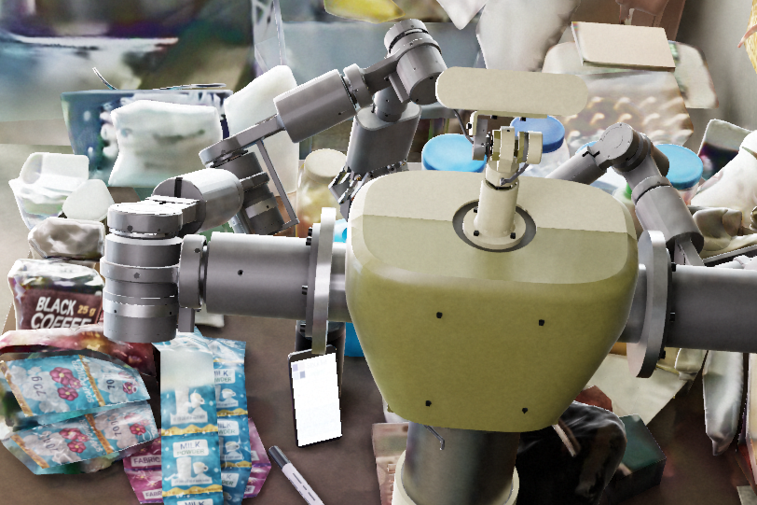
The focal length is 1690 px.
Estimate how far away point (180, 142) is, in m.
2.684
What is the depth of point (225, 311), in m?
1.909
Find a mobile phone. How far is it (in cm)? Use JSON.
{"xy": [323, 424], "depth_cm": 248.6}
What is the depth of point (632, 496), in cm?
244.1
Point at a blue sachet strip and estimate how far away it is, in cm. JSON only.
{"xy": [196, 432], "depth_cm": 243.4}
